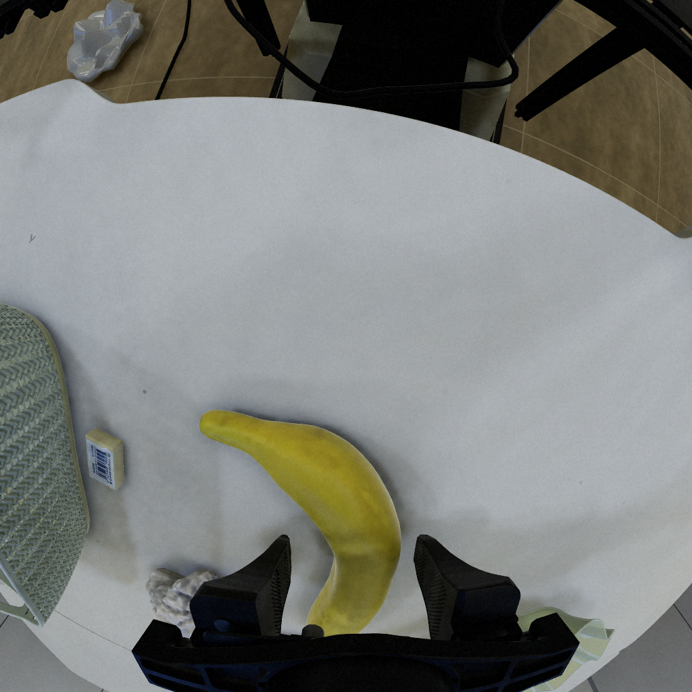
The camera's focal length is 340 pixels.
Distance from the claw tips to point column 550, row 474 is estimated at 118 mm.
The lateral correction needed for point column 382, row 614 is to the right.
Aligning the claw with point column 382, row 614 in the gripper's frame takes 23 mm to the right and 93 mm down.
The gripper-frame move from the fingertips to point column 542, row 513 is 118 mm to the right, 2 mm up and 17 mm forward.
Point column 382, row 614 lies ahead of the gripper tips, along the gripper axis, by 43 mm.
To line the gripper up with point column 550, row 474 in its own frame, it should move 113 mm to the right and 34 mm up.
